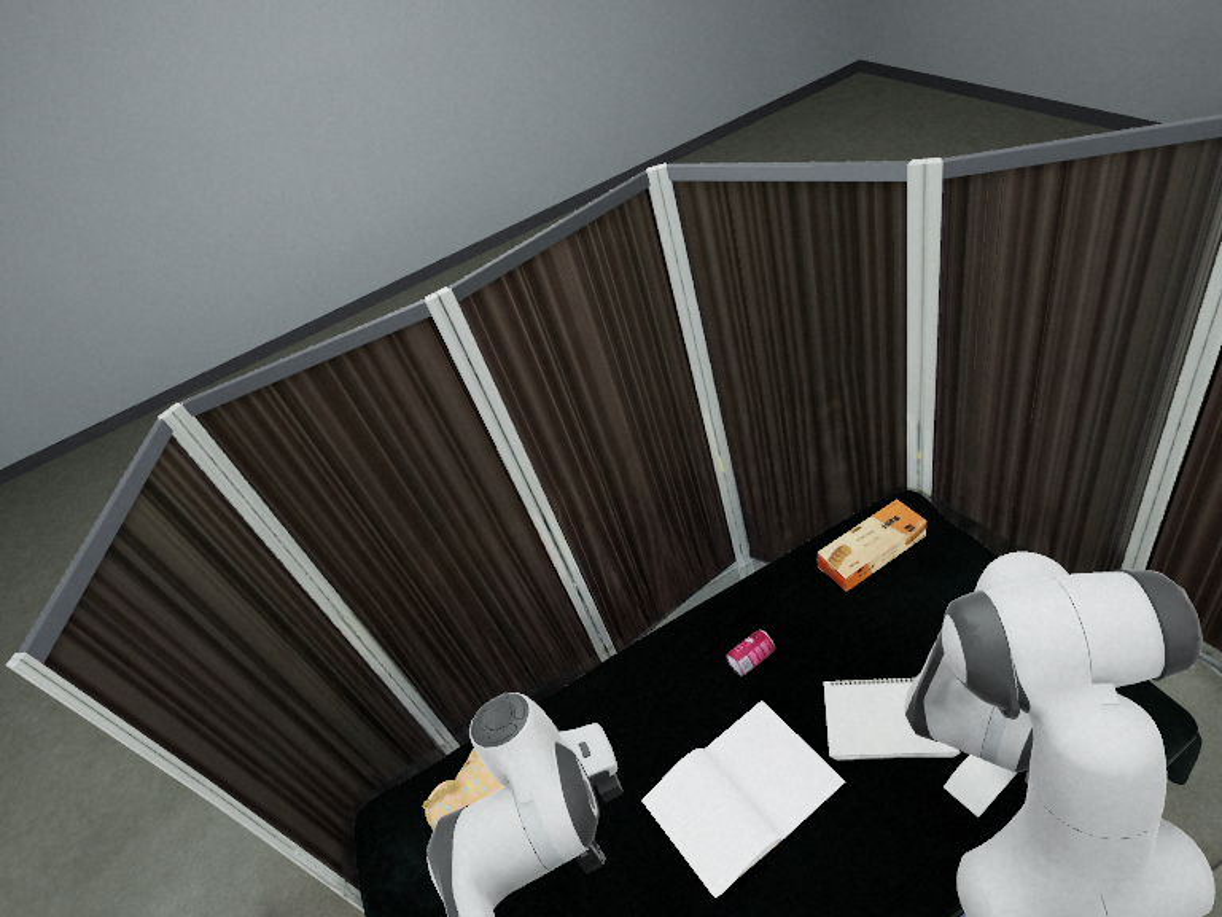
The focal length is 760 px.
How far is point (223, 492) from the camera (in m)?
1.416
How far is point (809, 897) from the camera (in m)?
1.208
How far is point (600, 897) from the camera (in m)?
1.288
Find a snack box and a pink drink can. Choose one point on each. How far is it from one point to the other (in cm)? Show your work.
Snack box: pixel (844, 567), depth ~ 156.9 cm
Pink drink can: pixel (762, 648), depth ~ 149.4 cm
Offset in the image plane ~ 23.6 cm
Depth offset = 156.9 - 149.4 = 7.5 cm
Distance = sqrt(offset in the image plane**2 + depth offset**2) = sqrt(23.6**2 + 7.5**2) = 24.8 cm
